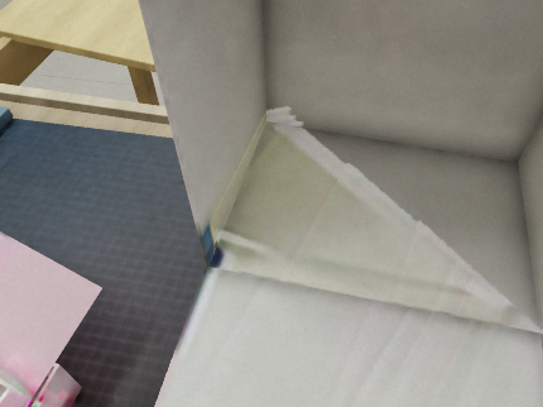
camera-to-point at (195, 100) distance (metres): 0.17
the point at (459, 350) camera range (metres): 0.20
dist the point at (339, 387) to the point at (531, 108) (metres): 0.17
